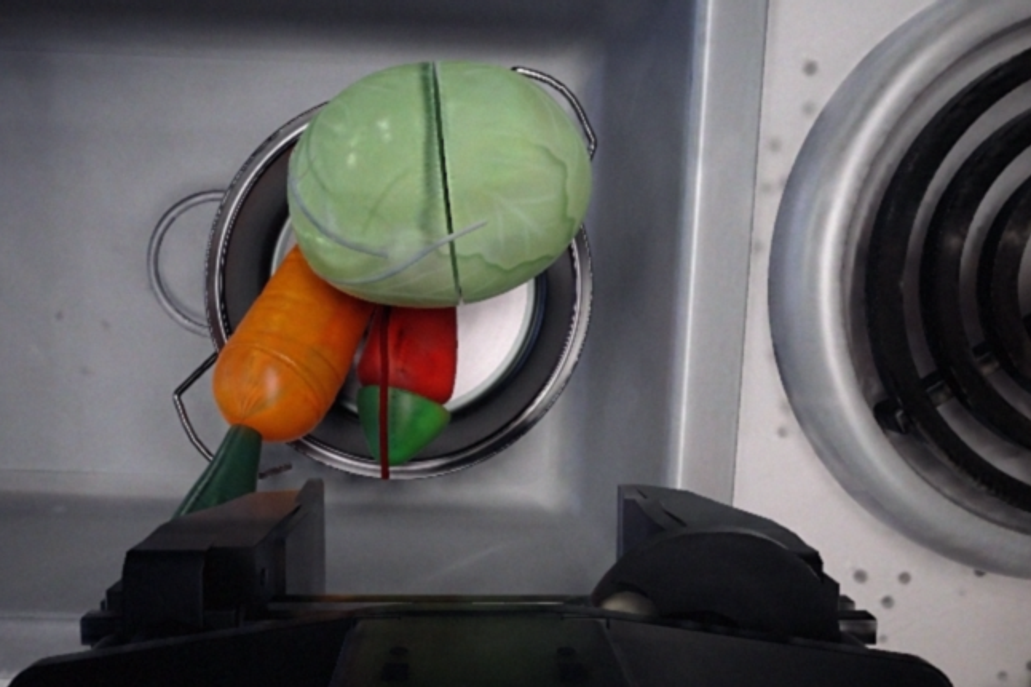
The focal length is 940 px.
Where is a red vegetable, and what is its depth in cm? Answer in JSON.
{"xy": [417, 347], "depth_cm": 23.9}
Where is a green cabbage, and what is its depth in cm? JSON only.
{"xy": [442, 157], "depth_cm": 21.1}
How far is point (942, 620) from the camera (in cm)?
22.3
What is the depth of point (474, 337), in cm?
27.6
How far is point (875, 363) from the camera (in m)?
0.202
